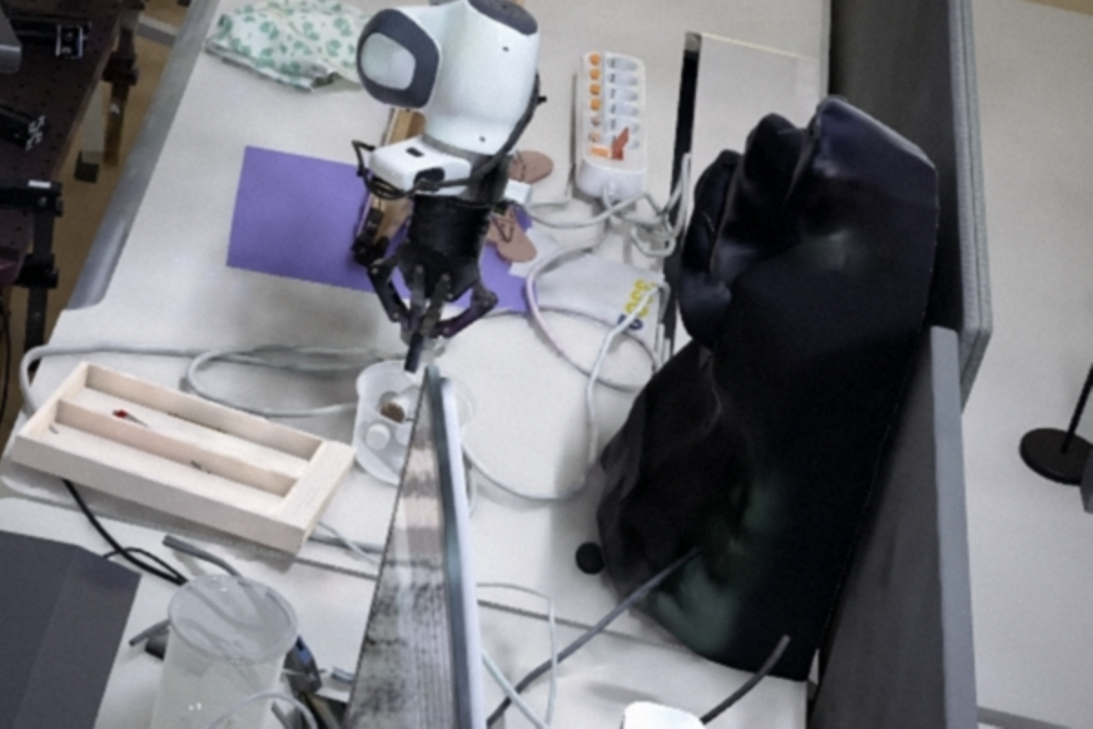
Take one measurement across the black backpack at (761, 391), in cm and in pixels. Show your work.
Physical size ≈ 50.7 cm
Edge pixels: (679, 643), (855, 107)
Size in pixels = √((855 − 679)² + (643 − 107)²) = 564 px
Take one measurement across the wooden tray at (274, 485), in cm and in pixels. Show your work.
Physical size ≈ 28.7 cm
Edge pixels: (40, 408), (331, 502)
Size in pixels = √((331 − 40)² + (502 − 408)²) = 306 px
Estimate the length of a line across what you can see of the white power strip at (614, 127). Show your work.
Physical size ≈ 8.0 cm
Edge pixels: (575, 127), (646, 127)
Size in pixels = 646 − 575 = 71 px
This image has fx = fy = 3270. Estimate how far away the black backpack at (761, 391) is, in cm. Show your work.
Depth = focal length × physical size ÷ size in pixels = 3270 × 50.7 ÷ 564 = 294.0 cm
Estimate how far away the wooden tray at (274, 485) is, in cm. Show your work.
Depth = focal length × physical size ÷ size in pixels = 3270 × 28.7 ÷ 306 = 306.7 cm
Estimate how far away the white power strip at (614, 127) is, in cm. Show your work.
Depth = focal length × physical size ÷ size in pixels = 3270 × 8.0 ÷ 71 = 368.5 cm
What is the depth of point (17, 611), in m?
2.751
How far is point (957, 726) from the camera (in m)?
2.283
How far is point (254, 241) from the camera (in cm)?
343.3
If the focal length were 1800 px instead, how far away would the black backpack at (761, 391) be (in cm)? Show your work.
Depth = focal length × physical size ÷ size in pixels = 1800 × 50.7 ÷ 564 = 161.8 cm
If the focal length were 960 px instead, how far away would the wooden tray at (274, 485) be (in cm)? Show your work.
Depth = focal length × physical size ÷ size in pixels = 960 × 28.7 ÷ 306 = 90.0 cm
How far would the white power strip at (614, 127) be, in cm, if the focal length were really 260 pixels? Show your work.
Depth = focal length × physical size ÷ size in pixels = 260 × 8.0 ÷ 71 = 29.3 cm
